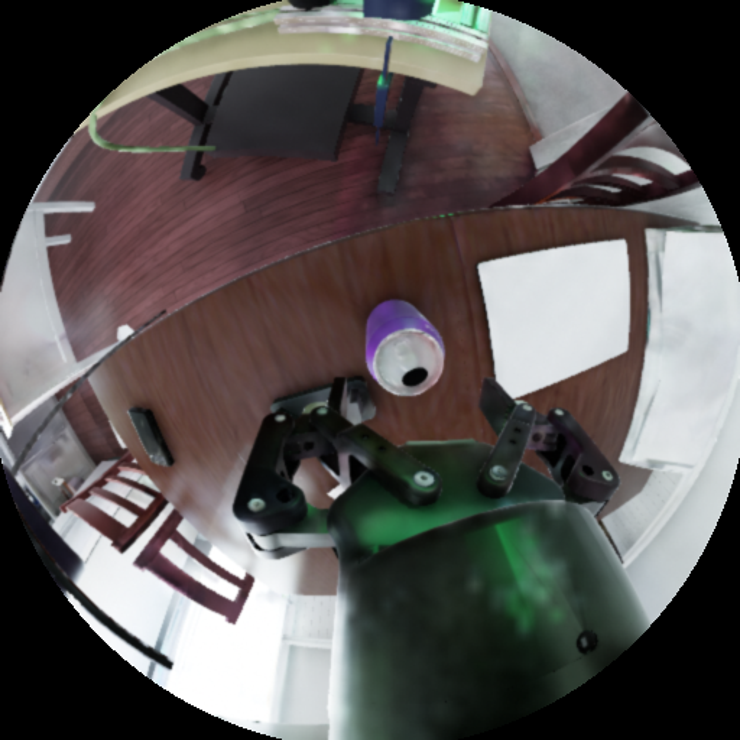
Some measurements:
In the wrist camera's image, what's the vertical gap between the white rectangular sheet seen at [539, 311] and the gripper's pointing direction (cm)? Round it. up: 3 cm
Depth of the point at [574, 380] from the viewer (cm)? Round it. 34 cm
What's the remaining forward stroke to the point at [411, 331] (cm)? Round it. 3 cm
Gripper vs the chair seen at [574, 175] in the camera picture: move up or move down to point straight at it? up
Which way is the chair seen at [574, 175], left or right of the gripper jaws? right
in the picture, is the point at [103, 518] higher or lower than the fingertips lower
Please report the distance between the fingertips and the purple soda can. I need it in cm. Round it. 3 cm
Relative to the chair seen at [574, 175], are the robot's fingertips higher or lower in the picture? lower
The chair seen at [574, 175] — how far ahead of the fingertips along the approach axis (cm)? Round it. 8 cm
